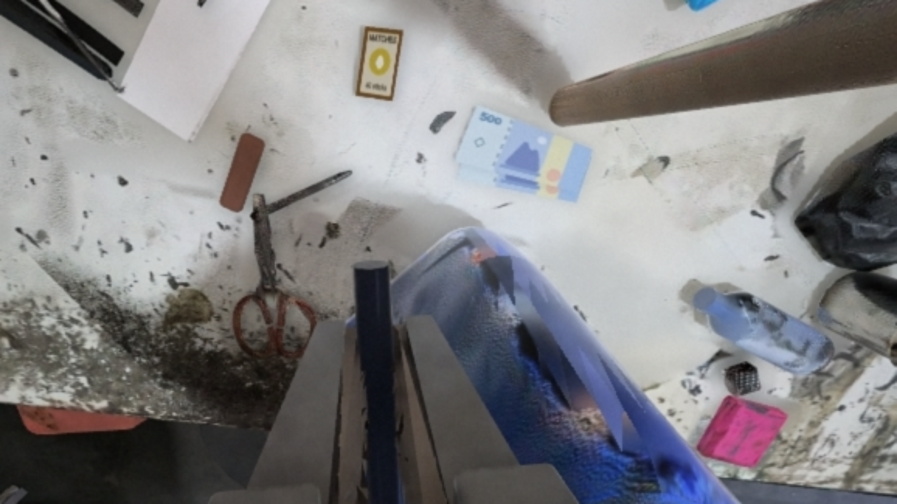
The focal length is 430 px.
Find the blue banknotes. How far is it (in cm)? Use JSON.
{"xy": [500, 132], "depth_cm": 43.7}
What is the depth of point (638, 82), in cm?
28.8
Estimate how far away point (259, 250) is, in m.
0.468
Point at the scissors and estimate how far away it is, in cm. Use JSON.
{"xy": [267, 283], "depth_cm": 48.5}
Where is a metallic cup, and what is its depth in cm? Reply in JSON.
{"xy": [874, 310], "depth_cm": 46.9}
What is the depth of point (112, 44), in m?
0.395
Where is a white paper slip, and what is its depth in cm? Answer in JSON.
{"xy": [166, 59], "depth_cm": 40.3}
